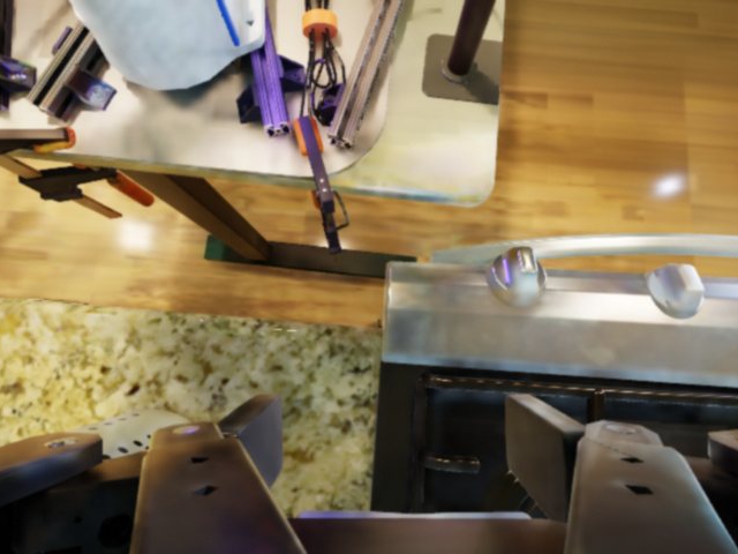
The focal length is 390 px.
What's the depth of point (735, 156) in this frame? Answer in a sentence. The estimated depth of point (735, 156) from the camera is 1.314 metres.
How do the stove knob at (512, 274) and point (183, 187) compare, which is closer to the camera? Answer in a sentence. Checking the stove knob at (512, 274) against point (183, 187), the one with less depth is the stove knob at (512, 274).
Determine whether point (452, 425) is positioned farther from the camera than point (554, 111). Return a boolean. False
Determine whether point (700, 257) or point (559, 345) is closer to the camera. Answer in a sentence. In this photo, of point (700, 257) and point (559, 345), the one closer to the camera is point (559, 345).
What's the range from the camera to point (234, 496)? Tell me briefly. The camera is separated from point (234, 496) by 0.038 metres.
The stove knob at (512, 274) from point (452, 425), distance? Answer in a sentence. Going straight from the stove knob at (512, 274) to point (452, 425) covers 0.141 metres.
